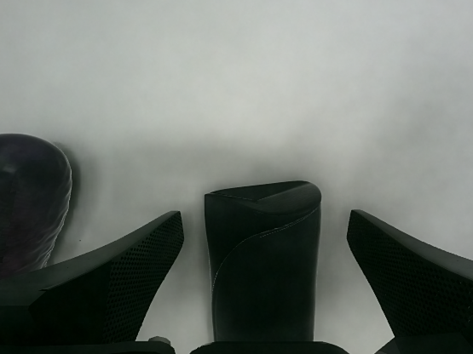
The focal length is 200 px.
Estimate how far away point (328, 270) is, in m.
0.144
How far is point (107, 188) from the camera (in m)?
0.132
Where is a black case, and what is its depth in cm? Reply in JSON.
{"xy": [244, 265], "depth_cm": 10.4}
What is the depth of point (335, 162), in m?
0.129
